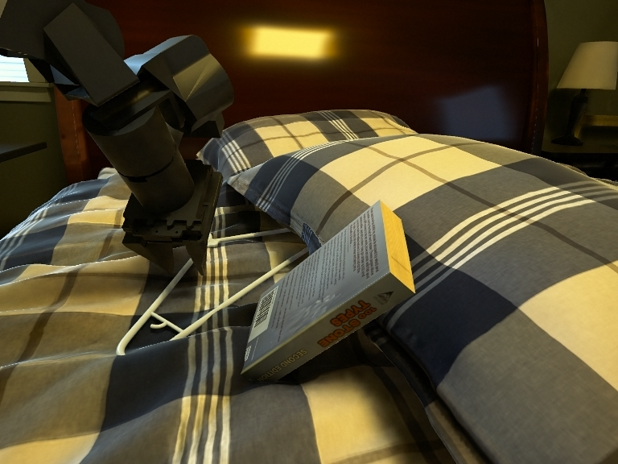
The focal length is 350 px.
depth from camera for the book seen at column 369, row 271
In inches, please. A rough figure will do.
9 in
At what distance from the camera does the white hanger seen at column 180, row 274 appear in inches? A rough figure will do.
17 in
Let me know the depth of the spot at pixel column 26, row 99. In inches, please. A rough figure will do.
56 in
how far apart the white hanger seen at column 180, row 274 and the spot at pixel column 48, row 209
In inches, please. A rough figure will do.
15 in
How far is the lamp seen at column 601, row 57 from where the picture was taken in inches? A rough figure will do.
55 in
